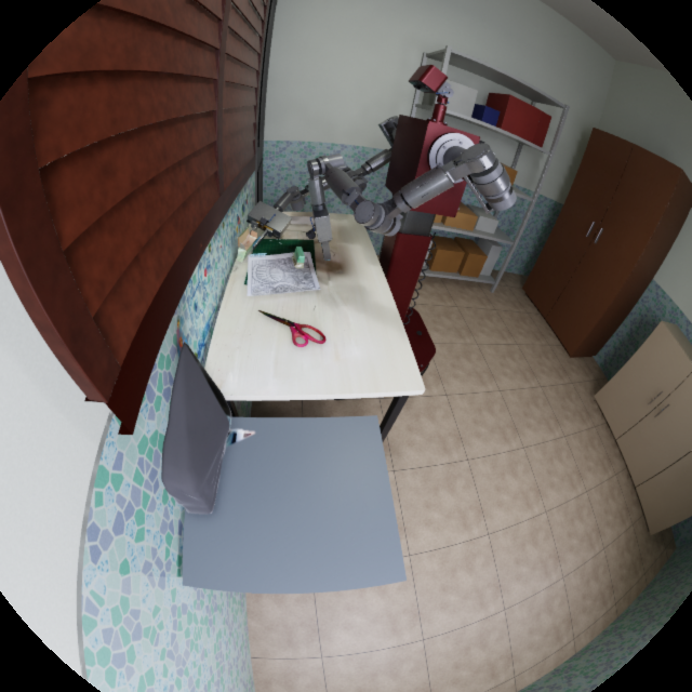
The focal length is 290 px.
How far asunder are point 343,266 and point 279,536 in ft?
2.645

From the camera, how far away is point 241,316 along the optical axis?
0.731m

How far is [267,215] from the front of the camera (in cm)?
96.3

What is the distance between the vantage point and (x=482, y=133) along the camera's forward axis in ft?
5.647

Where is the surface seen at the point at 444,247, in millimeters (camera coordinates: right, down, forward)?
(801, -801, 2181)

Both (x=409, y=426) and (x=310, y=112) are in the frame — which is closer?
(x=409, y=426)

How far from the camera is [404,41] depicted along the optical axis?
1185mm

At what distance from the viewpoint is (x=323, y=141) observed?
5.753 ft

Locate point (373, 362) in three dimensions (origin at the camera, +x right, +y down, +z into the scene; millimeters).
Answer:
(65, 39, 683)

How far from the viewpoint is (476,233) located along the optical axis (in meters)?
1.998

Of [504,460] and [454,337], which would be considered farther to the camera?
[454,337]

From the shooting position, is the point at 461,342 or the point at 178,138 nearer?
the point at 178,138

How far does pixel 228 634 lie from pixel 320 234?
1.217 metres

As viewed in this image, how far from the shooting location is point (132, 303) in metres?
0.300

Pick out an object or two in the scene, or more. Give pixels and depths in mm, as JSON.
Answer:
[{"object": "scissors", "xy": [295, 334], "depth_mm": 695}, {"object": "green cutting mat", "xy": [275, 243], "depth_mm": 1006}]

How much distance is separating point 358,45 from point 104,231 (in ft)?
7.083

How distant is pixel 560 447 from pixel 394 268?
4.921 feet

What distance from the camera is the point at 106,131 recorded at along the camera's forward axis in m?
0.166
